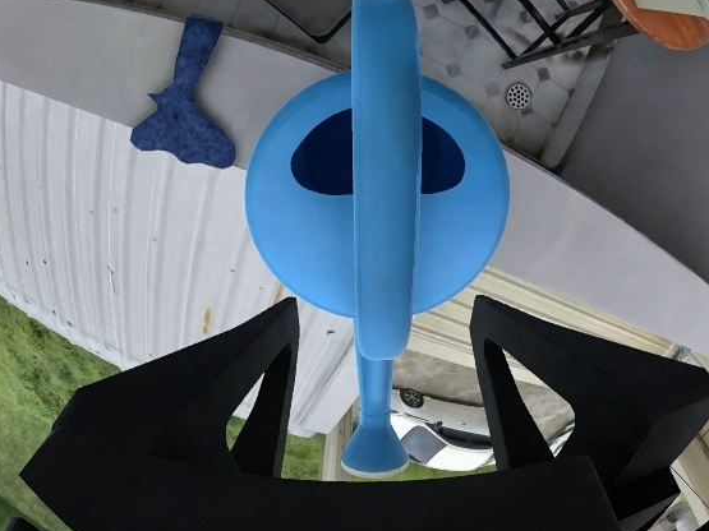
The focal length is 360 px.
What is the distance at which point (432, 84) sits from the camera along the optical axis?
137 mm

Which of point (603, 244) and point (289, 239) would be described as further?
point (603, 244)

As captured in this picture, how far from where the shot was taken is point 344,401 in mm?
1961

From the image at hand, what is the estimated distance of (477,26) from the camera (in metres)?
0.866

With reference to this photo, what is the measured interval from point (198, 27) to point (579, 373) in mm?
306

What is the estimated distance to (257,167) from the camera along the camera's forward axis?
6.10 inches

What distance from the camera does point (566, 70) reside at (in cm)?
91.0

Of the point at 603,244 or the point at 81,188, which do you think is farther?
the point at 81,188

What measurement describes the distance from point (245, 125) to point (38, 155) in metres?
1.740

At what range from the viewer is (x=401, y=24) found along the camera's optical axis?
90 mm

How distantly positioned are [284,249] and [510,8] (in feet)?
3.681

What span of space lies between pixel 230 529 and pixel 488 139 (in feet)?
0.526

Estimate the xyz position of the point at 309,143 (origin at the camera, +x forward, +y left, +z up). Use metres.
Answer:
(0.267, 0.035, 0.093)

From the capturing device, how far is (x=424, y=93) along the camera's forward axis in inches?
5.39

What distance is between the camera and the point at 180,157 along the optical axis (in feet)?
0.900

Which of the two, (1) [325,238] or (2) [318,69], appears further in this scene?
(2) [318,69]

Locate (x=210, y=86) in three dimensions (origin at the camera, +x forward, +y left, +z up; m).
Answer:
(0.250, 0.117, 0.141)
